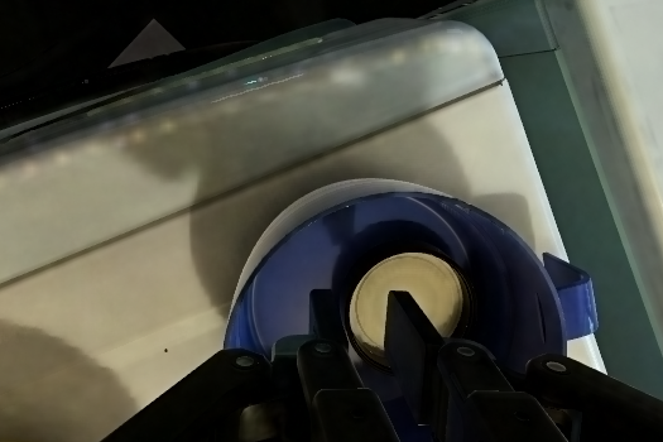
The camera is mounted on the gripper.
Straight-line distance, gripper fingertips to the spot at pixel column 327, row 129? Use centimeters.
Around 6.9 centimeters, I'd say.
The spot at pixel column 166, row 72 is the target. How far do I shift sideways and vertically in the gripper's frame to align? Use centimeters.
It's 10.3 centimeters left and 8.3 centimeters up in the gripper's frame.
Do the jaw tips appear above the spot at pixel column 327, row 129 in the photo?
No.
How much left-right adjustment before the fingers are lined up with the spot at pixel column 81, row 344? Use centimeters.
For the spot at pixel column 81, row 344: 10.1 centimeters left.
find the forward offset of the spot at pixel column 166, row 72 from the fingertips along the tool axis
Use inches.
9.5 inches in the pointing direction.
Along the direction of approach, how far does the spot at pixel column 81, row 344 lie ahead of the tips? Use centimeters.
The spot at pixel column 81, row 344 is 3.6 centimeters ahead.
